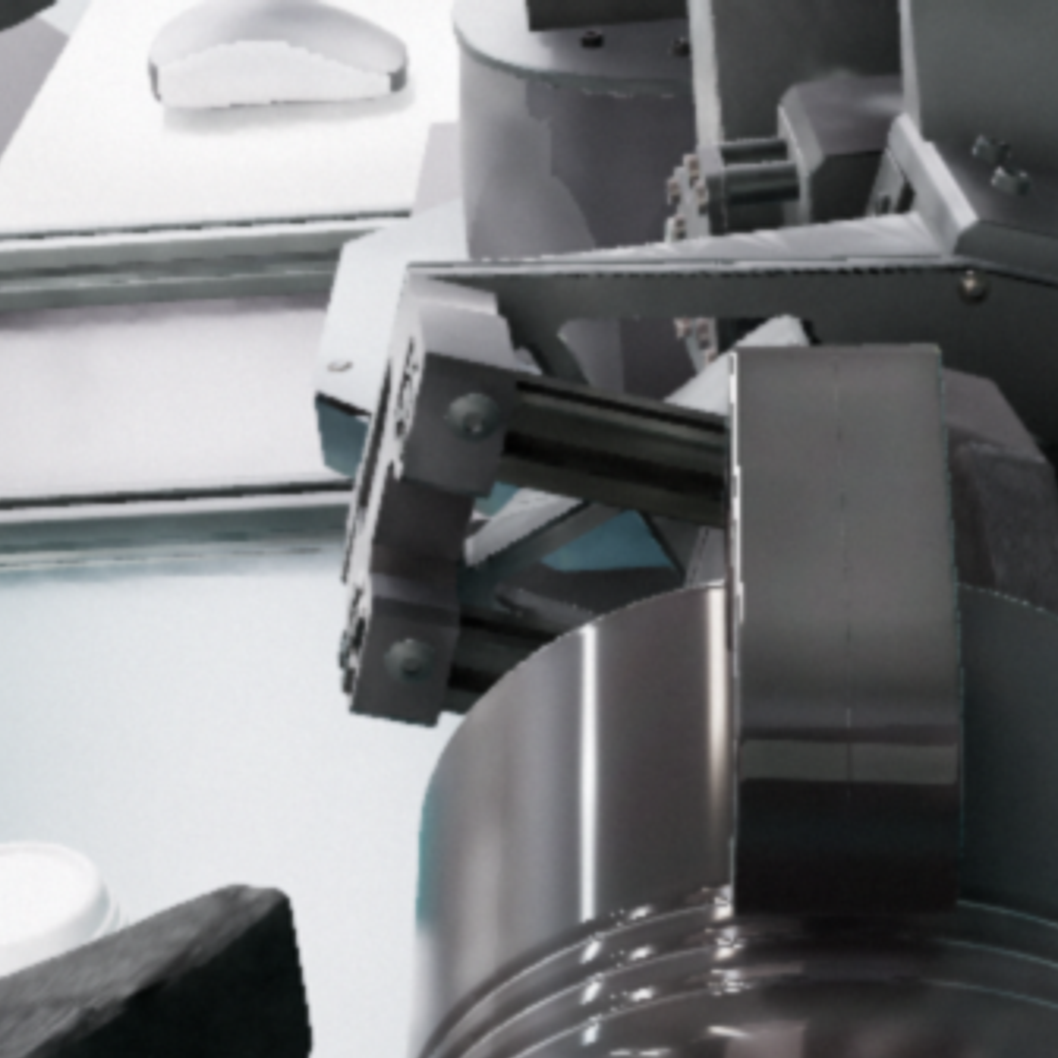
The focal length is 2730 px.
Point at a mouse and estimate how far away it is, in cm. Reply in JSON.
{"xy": [196, 51], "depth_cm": 99.3}
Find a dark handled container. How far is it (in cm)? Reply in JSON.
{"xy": [804, 936], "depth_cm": 20.6}
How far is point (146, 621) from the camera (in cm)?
66.0
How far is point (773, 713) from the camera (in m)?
0.19
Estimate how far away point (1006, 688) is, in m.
0.23
